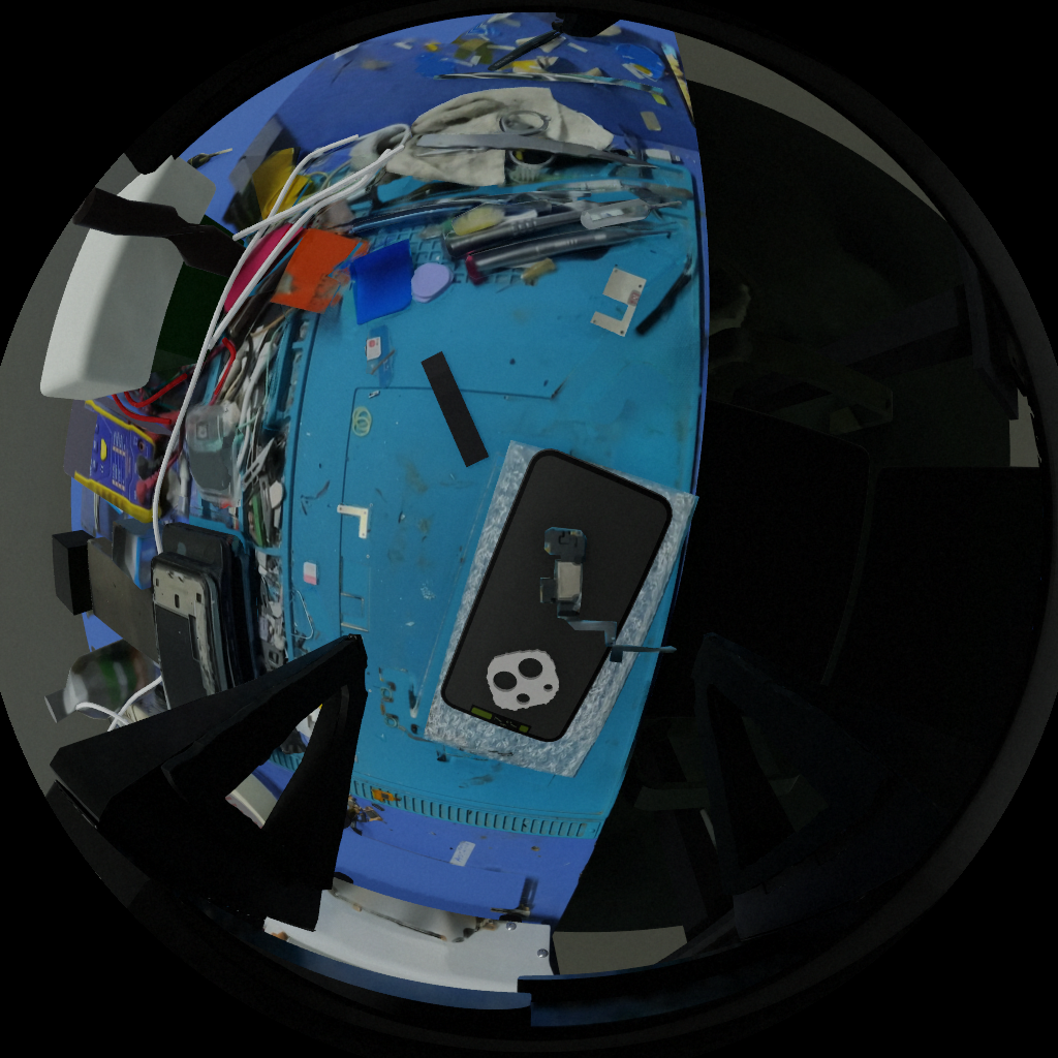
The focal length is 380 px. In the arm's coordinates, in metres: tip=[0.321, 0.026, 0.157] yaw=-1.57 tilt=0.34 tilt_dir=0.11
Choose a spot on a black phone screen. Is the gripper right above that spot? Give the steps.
Black phone screen: at (503, 593)
Spot straight below the gripper: (538, 580)
Gap right in the image ~ -0.016 m
Gap up in the image ~ -0.007 m
Image right, in the arm's axes = (cos(yaw), sin(yaw)) = (cos(-1.57), sin(-1.57)) = (0.001, -1.000)
Image up, in the arm's axes = (-sin(yaw), cos(yaw)) = (1.000, 0.001)
Move = gap right * image right + gap up * image up = -0.016 * (0.001, -1.000) + (-0.007) * (1.000, 0.001) = (-0.007, 0.016) m
Target = tip + move = (0.321, 0.026) + (-0.007, 0.016) = (0.314, 0.042) m
Length of the move = sqrt((-0.007)**2 + 0.016**2) = 0.017 m
Lined up (within 0.02 m)? 0.017 < 0.02, so yes
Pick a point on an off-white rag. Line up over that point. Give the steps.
Off-white rag: at (486, 120)
Spot straight below the gripper: (538, 580)
Gap right in the image ~ -0.026 m
Gap up in the image ~ 0.265 m
Image right, in the arm's axes = (cos(yaw), sin(yaw)) = (cos(-1.57), sin(-1.57)) = (0.001, -1.000)
Image up, in the arm's axes = (-sin(yaw), cos(yaw)) = (1.000, 0.001)
Move = gap right * image right + gap up * image up = -0.026 * (0.001, -1.000) + 0.265 * (1.000, 0.001) = (0.265, 0.026) m
Target = tip + move = (0.321, 0.026) + (0.265, 0.026) = (0.586, 0.052) m
Length of the move = sqrt(0.265**2 + 0.026**2) = 0.266 m
Lined up to begin with (within 0.02 m)? 0.266 >= 0.02, so no
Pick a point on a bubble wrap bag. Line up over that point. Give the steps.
Bubble wrap bag: at (609, 687)
Spot straight below the gripper: (538, 580)
Gap right in the image ~ 0.037 m
Gap up in the image ~ -0.061 m
Image right, in the arm's axes = (cos(yaw), sin(yaw)) = (cos(-1.57), sin(-1.57)) = (0.001, -1.000)
Image up, in the arm's axes = (-sin(yaw), cos(yaw)) = (1.000, 0.001)
Move = gap right * image right + gap up * image up = 0.037 * (0.001, -1.000) + (-0.061) * (1.000, 0.001) = (-0.061, -0.037) m
Target = tip + move = (0.321, 0.026) + (-0.061, -0.037) = (0.260, -0.011) m
Length of the move = sqrt((-0.061)**2 + (-0.037)**2) = 0.071 m
Lined up to begin with (within 0.02 m)? 0.071 >= 0.02, so no
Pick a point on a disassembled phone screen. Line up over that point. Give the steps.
Disassembled phone screen: at (201, 673)
Spot straight below the gripper: (538, 580)
Gap right in the image ~ -0.202 m
Gap up in the image ~ -0.060 m
Image right, in the arm's axes = (cos(yaw), sin(yaw)) = (cos(-1.57), sin(-1.57)) = (0.001, -1.000)
Image up, in the arm's axes = (-sin(yaw), cos(yaw)) = (1.000, 0.001)
Move = gap right * image right + gap up * image up = -0.202 * (0.001, -1.000) + (-0.060) * (1.000, 0.001) = (-0.060, 0.202) m
Target = tip + move = (0.321, 0.026) + (-0.060, 0.202) = (0.261, 0.228) m
Length of the move = sqrt((-0.060)**2 + 0.202**2) = 0.211 m
Lined up to begin with (within 0.02 m)? 0.211 >= 0.02, so no
